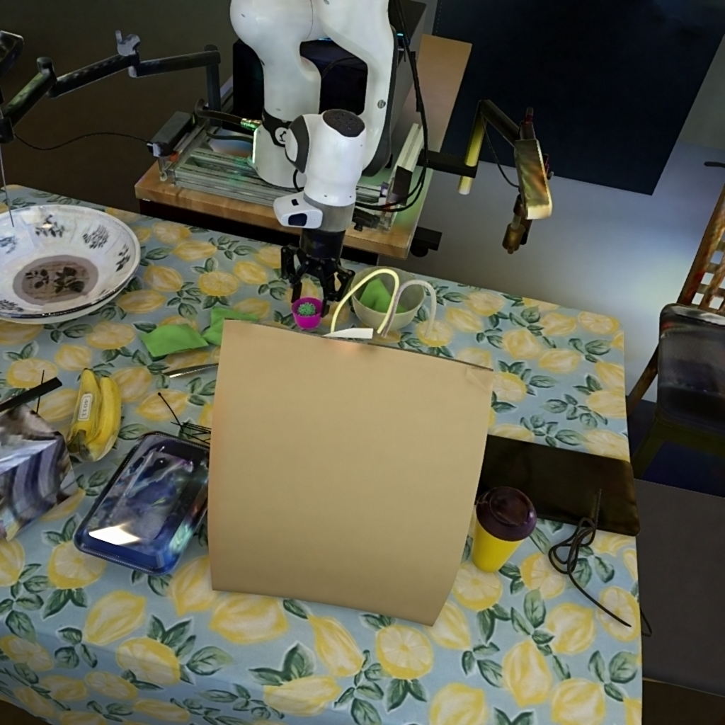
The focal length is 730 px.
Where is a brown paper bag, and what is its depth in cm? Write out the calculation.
Position in the image: (389, 502)
Opposite edges: (212, 419), (483, 458)
Size in pixels = √((483 - 212)² + (458 - 419)²) = 274 px
True size ≈ 31.5 cm
Depth = focal length × true size / size in pixels = 730 × 31.5 / 274 = 83.9 cm
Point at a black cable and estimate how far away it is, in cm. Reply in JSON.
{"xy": [578, 545], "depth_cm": 110.5}
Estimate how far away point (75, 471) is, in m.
1.114
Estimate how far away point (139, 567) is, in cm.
96.6
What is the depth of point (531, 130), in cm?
146.8
